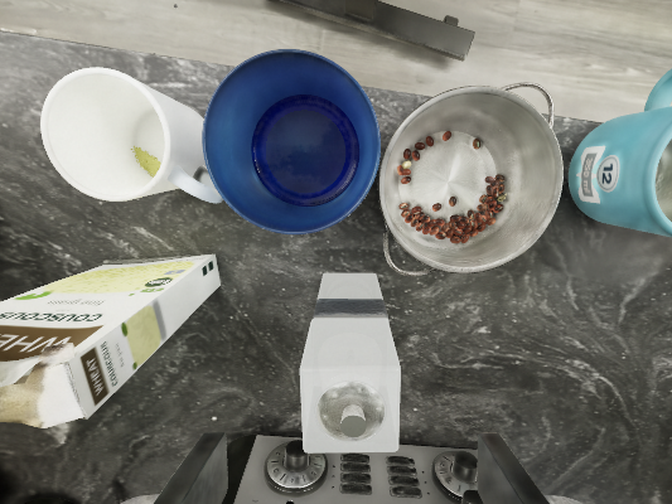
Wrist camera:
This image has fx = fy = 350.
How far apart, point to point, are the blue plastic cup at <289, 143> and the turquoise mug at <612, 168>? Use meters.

0.210

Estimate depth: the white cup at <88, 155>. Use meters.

0.235

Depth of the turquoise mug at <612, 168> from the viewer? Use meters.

0.224

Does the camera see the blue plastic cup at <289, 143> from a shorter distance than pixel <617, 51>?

Yep.

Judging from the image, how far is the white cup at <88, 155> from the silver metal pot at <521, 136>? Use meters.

0.294

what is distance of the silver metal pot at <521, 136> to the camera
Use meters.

0.251

